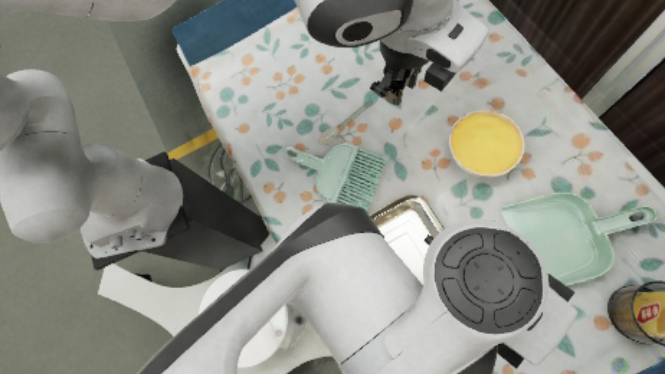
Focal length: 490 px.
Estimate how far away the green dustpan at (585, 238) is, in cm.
72.4
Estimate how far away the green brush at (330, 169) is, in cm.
93.5
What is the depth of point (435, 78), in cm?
58.3
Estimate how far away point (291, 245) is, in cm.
39.0
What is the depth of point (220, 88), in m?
1.052
